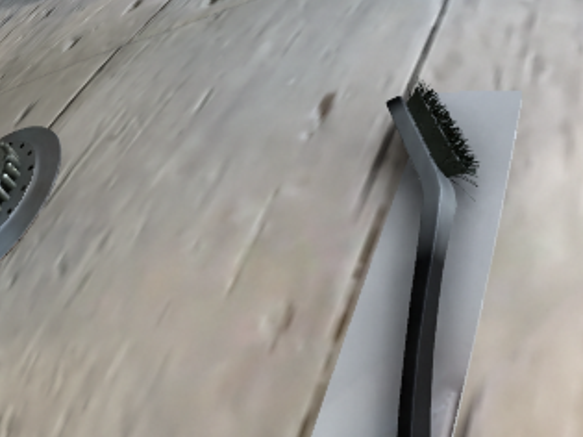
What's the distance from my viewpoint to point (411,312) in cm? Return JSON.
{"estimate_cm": 13.3}
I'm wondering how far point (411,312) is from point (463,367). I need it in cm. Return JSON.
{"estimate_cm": 2.0}
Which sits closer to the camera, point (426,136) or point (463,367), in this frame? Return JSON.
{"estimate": "point (463,367)"}
